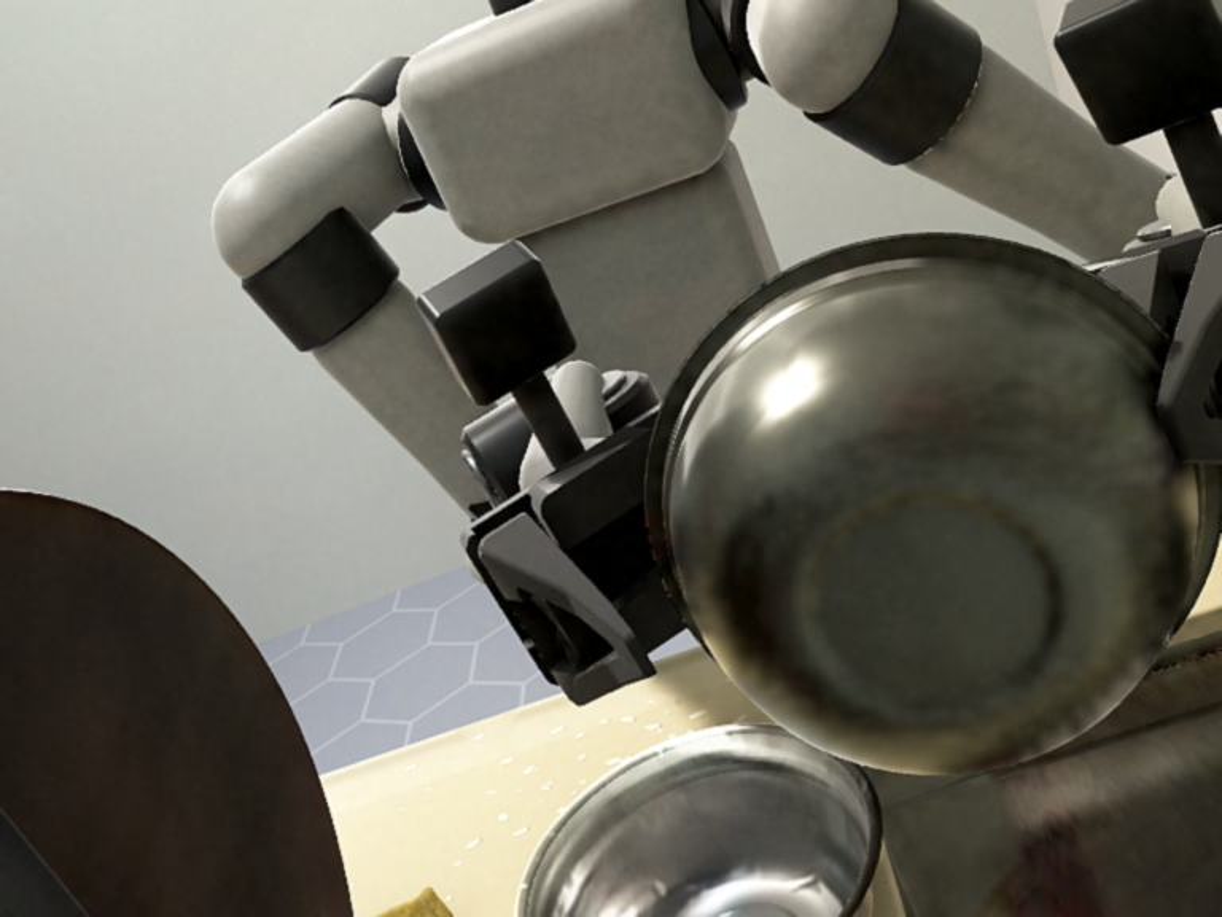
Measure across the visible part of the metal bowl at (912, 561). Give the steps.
Actual size ≈ 13.9 cm
Edges: (740, 690), (1131, 299)
Size in the image = √((1131 - 740)² + (690 - 299)²) = 553 px
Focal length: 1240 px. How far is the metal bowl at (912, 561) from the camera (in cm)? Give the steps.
Depth = focal length × actual size / size in the image = 1240 × 13.9 / 553 = 31.2 cm
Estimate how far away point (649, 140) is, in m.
0.770
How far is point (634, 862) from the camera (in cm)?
52.6
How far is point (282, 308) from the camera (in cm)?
79.6
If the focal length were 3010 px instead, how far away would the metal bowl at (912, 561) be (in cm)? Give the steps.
Depth = focal length × actual size / size in the image = 3010 × 13.9 / 553 = 75.7 cm
